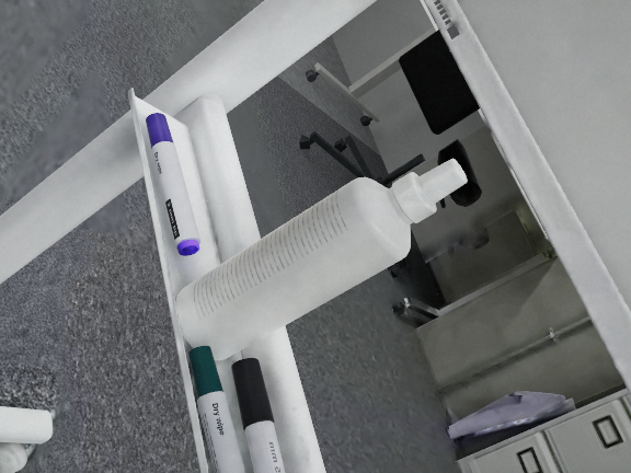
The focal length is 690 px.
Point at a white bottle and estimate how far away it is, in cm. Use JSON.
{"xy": [307, 273], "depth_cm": 38.5}
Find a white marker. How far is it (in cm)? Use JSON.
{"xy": [183, 207], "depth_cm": 46.7}
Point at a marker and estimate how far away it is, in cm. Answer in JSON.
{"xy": [264, 452], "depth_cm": 40.7}
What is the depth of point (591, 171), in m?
0.371
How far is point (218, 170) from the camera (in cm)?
53.6
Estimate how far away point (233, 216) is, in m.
0.514
